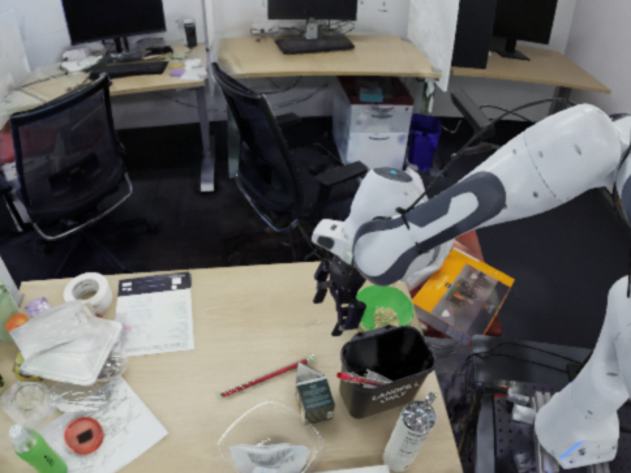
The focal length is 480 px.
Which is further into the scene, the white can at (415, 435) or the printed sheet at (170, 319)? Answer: printed sheet
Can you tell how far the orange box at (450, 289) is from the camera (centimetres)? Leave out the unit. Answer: 153.2
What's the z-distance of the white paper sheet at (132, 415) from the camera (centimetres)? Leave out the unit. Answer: 97.6
